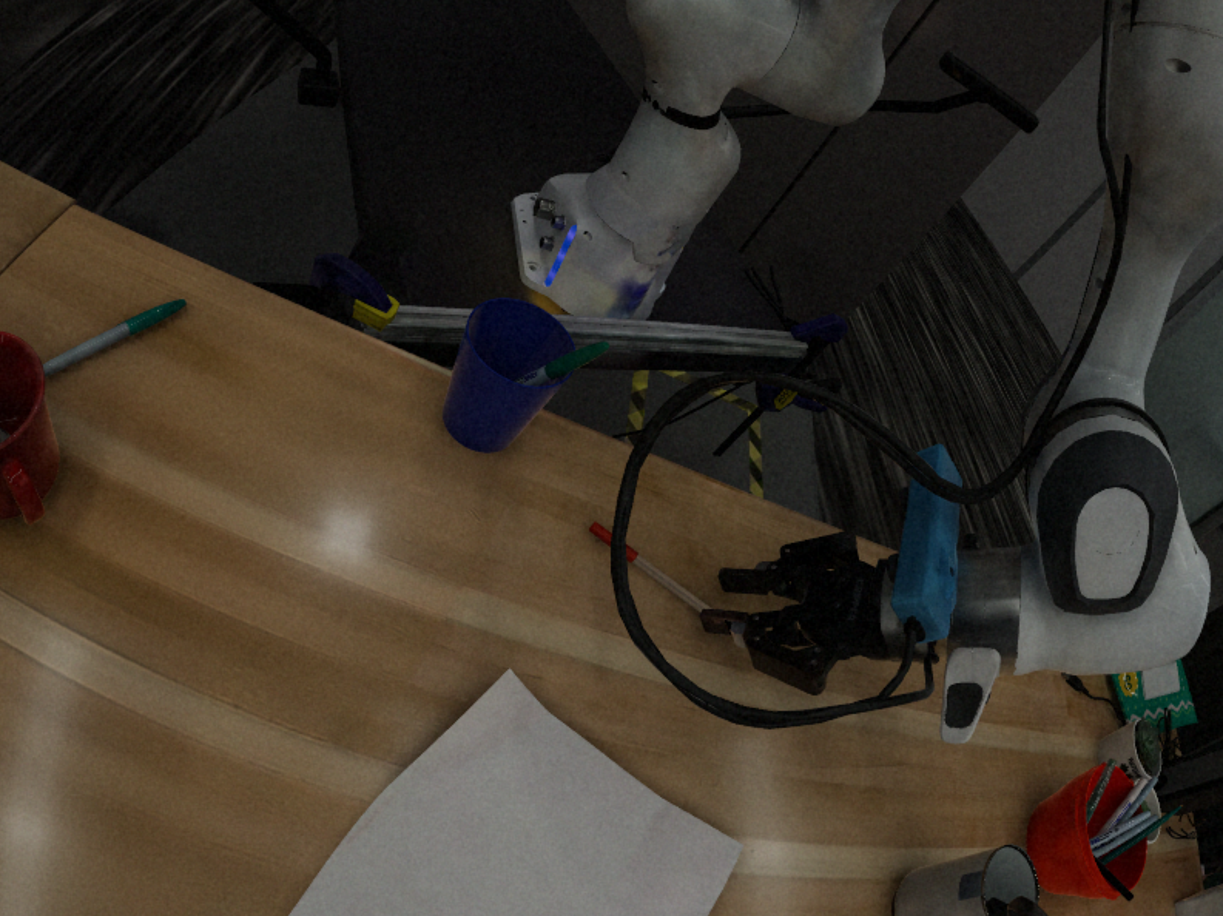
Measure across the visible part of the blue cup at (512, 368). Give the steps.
Real span ~ 11.5 cm
Opposite edges: (488, 453), (532, 304)
Apparent span = sqrt((532 - 488)**2 + (453 - 304)**2) = 155 px
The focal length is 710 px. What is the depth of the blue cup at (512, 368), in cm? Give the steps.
Distance from the camera = focal length * real span / apparent span = 710 * 11.5 / 155 = 52.7 cm
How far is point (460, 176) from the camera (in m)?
0.81
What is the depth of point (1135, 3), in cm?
25.1
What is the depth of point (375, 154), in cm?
76.0
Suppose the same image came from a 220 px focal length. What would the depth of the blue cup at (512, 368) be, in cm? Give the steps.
Distance from the camera = focal length * real span / apparent span = 220 * 11.5 / 155 = 16.3 cm
